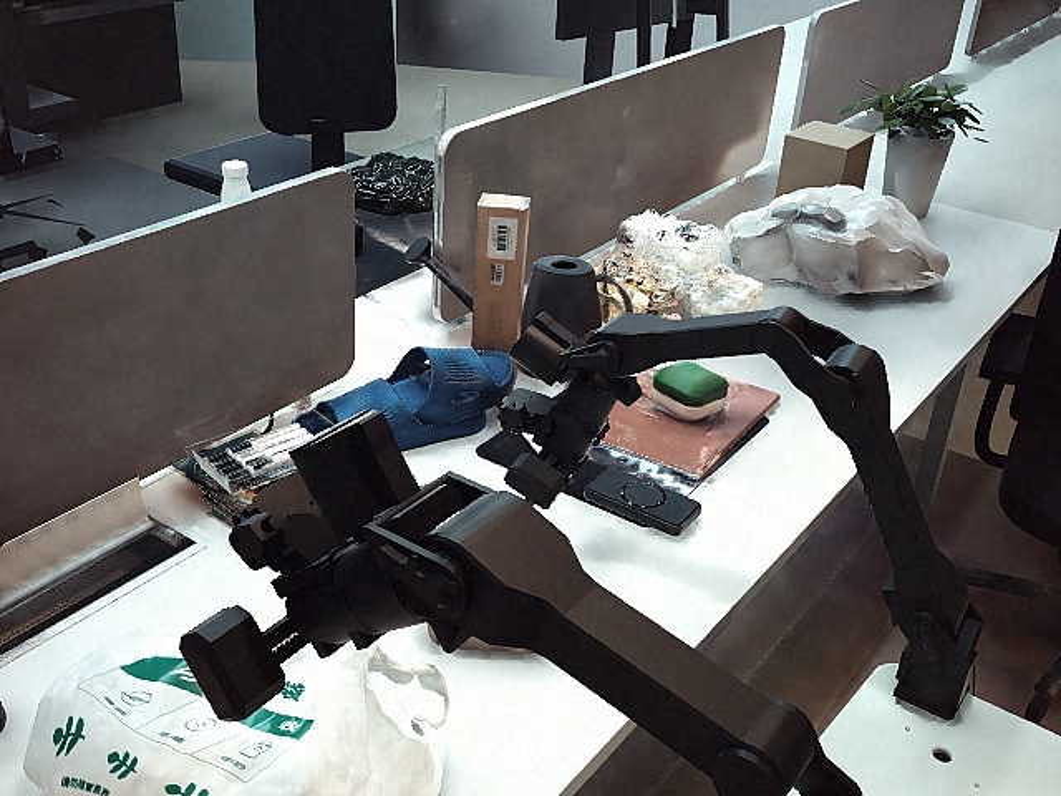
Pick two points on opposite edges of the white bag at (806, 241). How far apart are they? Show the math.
Physical size ≈ 38.0 cm
Edge pixels: (726, 243), (928, 238)
Apparent size = sqrt((928 - 726)^2 + (243 - 238)^2) = 202 px
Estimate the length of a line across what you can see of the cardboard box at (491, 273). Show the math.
Physical size ≈ 7.1 cm
Edge pixels: (474, 272), (523, 276)
Apparent size = sqrt((523 - 474)^2 + (276 - 272)^2) = 49 px
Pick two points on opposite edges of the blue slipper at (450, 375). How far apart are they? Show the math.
Physical size ≈ 10.7 cm
Edge pixels: (450, 348), (450, 422)
Apparent size = 422 - 348 = 74 px
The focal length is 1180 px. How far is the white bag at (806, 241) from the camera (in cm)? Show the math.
Distance = focal length * physical size / apparent size = 1180 * 38.0 / 202 = 222.0 cm
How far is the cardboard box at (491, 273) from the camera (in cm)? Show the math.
Distance = focal length * physical size / apparent size = 1180 * 7.1 / 49 = 171.0 cm
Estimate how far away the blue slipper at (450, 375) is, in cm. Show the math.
Distance = focal length * physical size / apparent size = 1180 * 10.7 / 74 = 170.6 cm
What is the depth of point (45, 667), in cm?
122.3
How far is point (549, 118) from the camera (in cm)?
197.9
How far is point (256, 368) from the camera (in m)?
1.597
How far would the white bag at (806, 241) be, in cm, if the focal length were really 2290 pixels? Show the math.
Distance = focal length * physical size / apparent size = 2290 * 38.0 / 202 = 430.8 cm
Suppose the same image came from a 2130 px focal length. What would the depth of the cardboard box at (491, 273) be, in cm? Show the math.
Distance = focal length * physical size / apparent size = 2130 * 7.1 / 49 = 308.6 cm
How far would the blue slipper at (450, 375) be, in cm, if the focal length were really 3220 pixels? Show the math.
Distance = focal length * physical size / apparent size = 3220 * 10.7 / 74 = 465.6 cm
